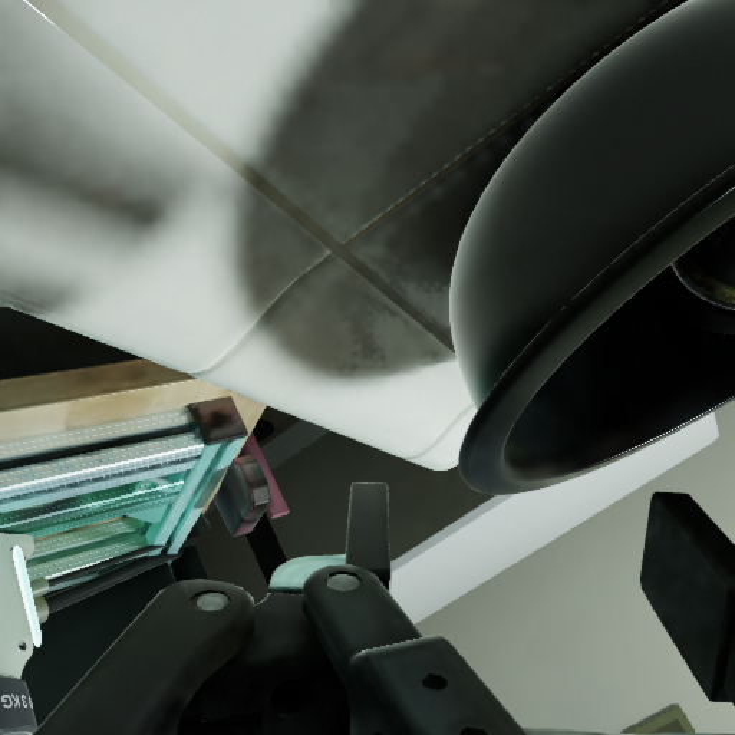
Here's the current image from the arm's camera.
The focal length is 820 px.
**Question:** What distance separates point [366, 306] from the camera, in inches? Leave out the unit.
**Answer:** 9.0

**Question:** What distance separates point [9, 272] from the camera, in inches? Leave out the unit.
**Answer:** 5.8

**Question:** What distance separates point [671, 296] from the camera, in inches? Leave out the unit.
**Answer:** 10.2

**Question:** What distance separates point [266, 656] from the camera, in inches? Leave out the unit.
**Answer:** 4.4

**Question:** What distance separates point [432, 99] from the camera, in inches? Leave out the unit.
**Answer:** 6.7

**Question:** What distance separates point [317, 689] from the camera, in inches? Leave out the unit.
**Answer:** 4.5

